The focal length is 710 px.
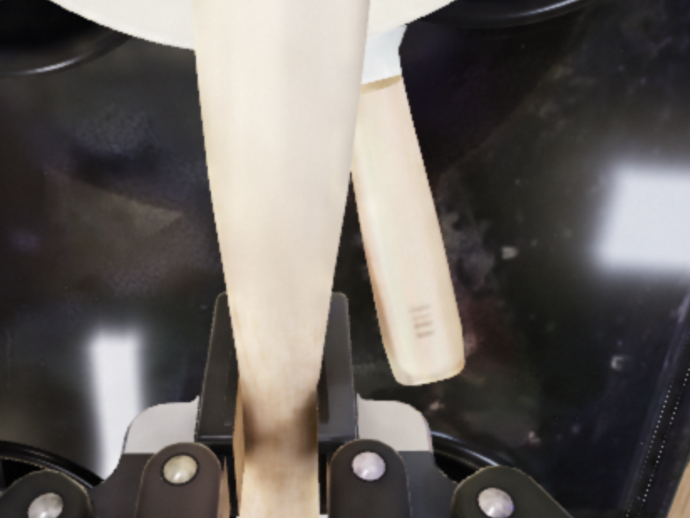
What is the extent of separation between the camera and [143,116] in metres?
0.326

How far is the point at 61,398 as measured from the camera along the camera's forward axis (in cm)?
41.6

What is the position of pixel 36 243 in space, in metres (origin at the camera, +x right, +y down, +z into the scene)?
(-0.166, -0.010, 0.362)

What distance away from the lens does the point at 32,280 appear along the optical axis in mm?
373

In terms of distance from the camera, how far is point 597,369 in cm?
40.6

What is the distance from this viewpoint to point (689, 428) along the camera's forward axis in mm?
421

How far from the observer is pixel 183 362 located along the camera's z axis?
15.85 inches

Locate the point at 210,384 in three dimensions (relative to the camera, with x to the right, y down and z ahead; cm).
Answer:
(-2.5, 2.1, 12.6)

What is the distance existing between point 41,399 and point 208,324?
0.118 meters

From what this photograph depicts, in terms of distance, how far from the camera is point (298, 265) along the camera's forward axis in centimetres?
10.4

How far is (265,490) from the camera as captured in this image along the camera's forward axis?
145 millimetres

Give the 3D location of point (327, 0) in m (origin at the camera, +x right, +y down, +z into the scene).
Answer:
(-0.003, -0.032, 0.082)

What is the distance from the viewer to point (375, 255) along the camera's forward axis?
29.8cm
